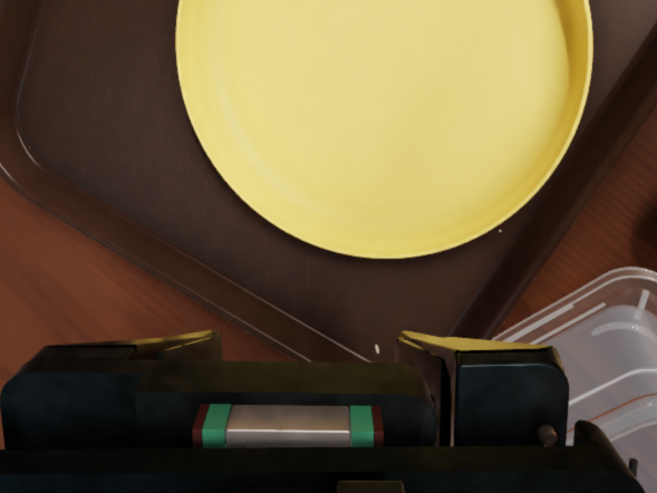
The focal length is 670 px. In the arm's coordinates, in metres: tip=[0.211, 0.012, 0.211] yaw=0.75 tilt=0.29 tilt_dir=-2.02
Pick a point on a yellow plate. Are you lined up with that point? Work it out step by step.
Yellow plate: at (350, 123)
Spot straight below the gripper: (395, 198)
Gap right in the image ≈ -0.023 m
Gap up in the image ≈ 0.036 m
Image right, in the arm's axes = (cos(yaw), sin(yaw)) = (cos(0.75), sin(0.75)) = (0.732, 0.682)
Image up, in the arm's axes = (-sin(yaw), cos(yaw)) = (-0.682, 0.732)
Move = gap right × image right + gap up × image up = -0.023 × (0.732, 0.682) + 0.036 × (-0.682, 0.732) = (-0.041, 0.011) m
New position = tip + move = (0.211, 0.012) + (-0.041, 0.011) = (0.170, 0.023) m
Length of the move = √((-0.041)² + 0.011²) = 0.042 m
Lined up (within 0.02 m)? 0.042 ≥ 0.02, so no
